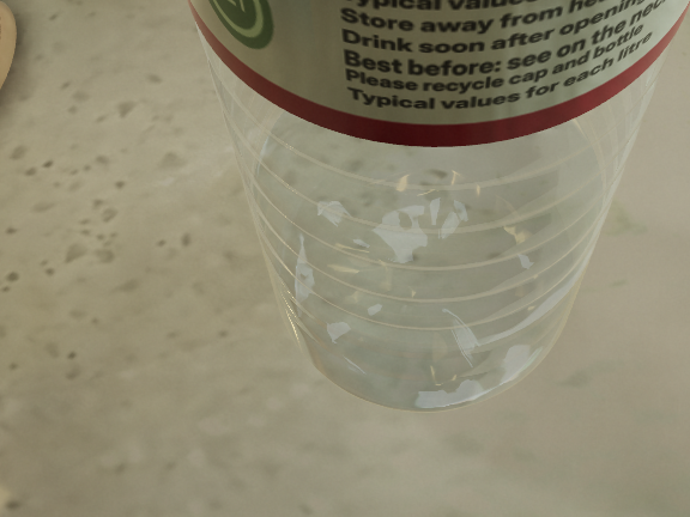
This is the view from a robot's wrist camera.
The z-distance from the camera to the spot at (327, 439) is 18.1 cm.
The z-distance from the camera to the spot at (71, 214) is 20.8 cm.
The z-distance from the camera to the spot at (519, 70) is 8.5 cm.
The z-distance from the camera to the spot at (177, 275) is 20.0 cm.
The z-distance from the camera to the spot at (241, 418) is 18.4 cm.
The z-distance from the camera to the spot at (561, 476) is 17.6 cm.
